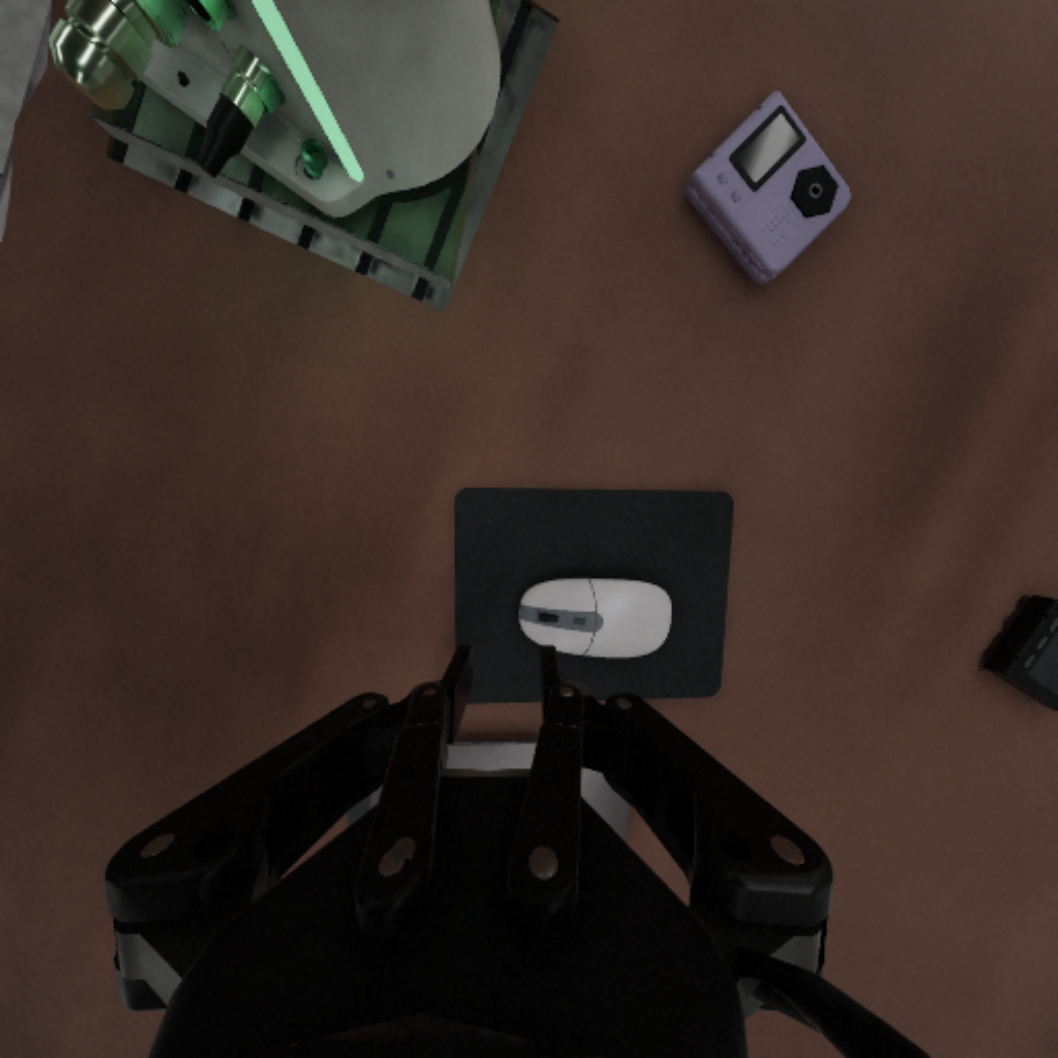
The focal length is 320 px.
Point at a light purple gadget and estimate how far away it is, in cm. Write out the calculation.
Location: (784, 205)
Edge pixels: (723, 142), (815, 237)
Apparent span = √((815 - 723)² + (237 - 142)²) = 132 px
Real span ≈ 8.6 cm
Distance = focal length · real span / apparent span = 320 · 8.6 / 132 = 20.8 cm
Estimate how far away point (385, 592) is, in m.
0.23
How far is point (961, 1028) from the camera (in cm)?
30.7
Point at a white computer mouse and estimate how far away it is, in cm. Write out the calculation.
Location: (623, 618)
Edge pixels: (519, 617), (671, 617)
Apparent span = 671 - 519 = 152 px
Real span ≈ 11.1 cm
Distance = focal length · real span / apparent span = 320 · 11.1 / 152 = 23.4 cm
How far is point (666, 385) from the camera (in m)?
0.23
